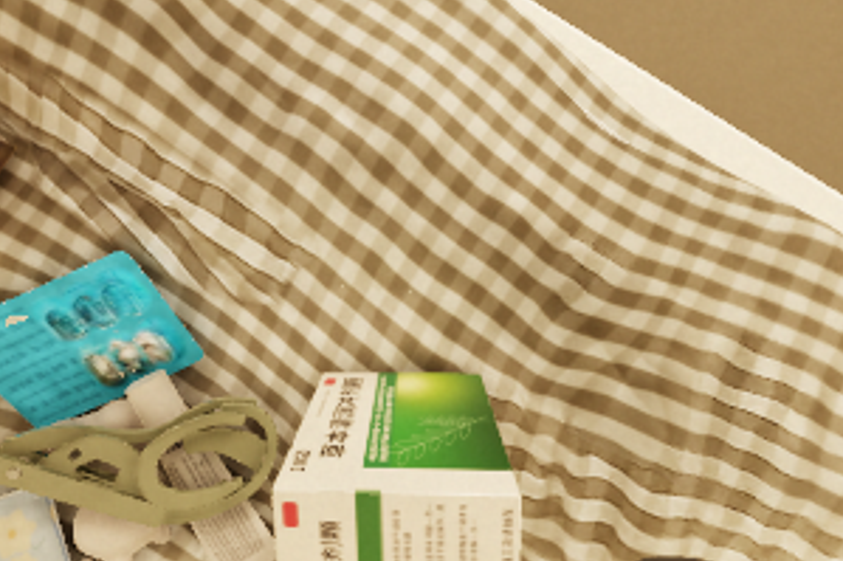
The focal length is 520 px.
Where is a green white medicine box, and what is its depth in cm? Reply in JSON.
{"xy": [410, 514], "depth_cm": 15.0}
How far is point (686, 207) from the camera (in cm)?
24.7
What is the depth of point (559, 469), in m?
0.24
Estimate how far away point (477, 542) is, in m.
0.15
